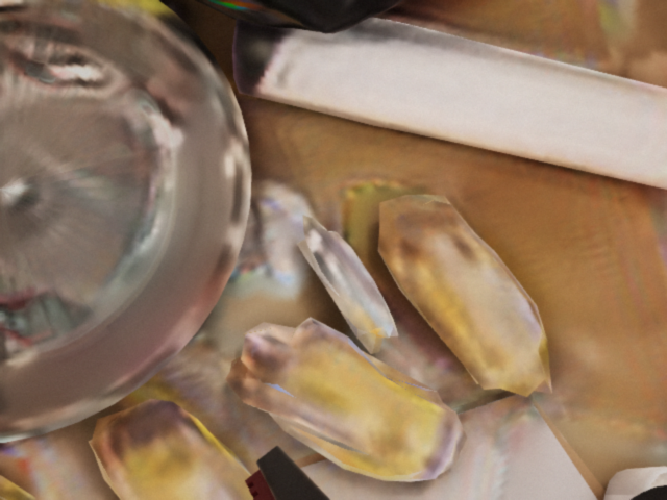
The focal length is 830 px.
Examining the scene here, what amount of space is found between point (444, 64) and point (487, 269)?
6.4 centimetres

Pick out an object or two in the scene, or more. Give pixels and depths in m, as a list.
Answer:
- long white bar (492, 99): 0.250 m
- wrapped sweet (364, 391): 0.227 m

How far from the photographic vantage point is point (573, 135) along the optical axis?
9.83 inches

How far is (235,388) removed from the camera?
23.4 centimetres

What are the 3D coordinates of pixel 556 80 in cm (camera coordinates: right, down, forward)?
(6.7, -5.1, 24.9)

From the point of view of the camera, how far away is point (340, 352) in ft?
0.76

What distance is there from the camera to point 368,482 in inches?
9.13

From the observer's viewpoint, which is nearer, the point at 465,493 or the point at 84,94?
the point at 465,493

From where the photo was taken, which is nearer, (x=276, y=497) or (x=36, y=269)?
(x=276, y=497)

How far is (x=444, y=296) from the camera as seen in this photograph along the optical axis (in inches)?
9.30

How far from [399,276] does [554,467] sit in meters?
0.07

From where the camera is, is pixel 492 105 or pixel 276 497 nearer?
pixel 276 497

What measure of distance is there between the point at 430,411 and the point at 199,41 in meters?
0.13

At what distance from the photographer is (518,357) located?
232mm

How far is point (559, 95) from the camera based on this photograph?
0.817 feet

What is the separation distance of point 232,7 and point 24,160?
8.2 centimetres

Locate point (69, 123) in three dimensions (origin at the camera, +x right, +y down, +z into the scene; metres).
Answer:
(-0.084, -0.040, 0.265)

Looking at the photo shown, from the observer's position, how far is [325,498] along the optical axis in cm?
11.3
